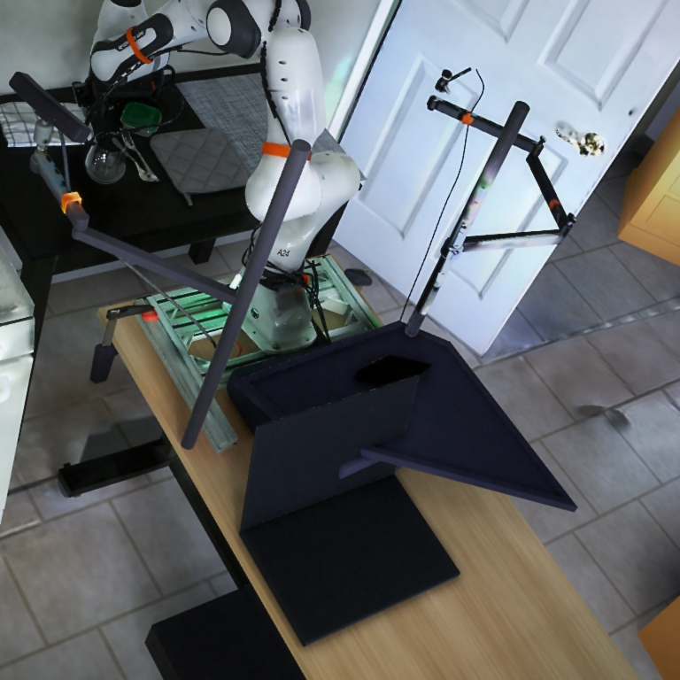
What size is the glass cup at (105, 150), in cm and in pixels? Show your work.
Real size ≈ 11.7 cm
Edges: (104, 184), (106, 132)
Apparent size = sqrt((106 - 104)^2 + (184 - 132)^2) = 52 px
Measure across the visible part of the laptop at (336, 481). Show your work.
Real size ≈ 40.3 cm
Edges: (313, 408), (378, 613)
Apparent size = sqrt((378 - 313)^2 + (613 - 408)^2) = 215 px
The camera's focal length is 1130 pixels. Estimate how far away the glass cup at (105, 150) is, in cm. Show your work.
Distance from the camera = focal length * real size / apparent size = 1130 * 11.7 / 52 = 254.2 cm
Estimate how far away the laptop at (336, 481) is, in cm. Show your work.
Distance from the camera = focal length * real size / apparent size = 1130 * 40.3 / 215 = 211.8 cm
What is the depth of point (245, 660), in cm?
253.0
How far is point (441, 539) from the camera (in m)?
2.258
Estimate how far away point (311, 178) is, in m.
2.161
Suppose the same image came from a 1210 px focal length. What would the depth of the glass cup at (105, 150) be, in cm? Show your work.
Distance from the camera = focal length * real size / apparent size = 1210 * 11.7 / 52 = 272.2 cm
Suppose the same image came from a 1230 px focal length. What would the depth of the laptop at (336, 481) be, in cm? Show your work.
Distance from the camera = focal length * real size / apparent size = 1230 * 40.3 / 215 = 230.6 cm
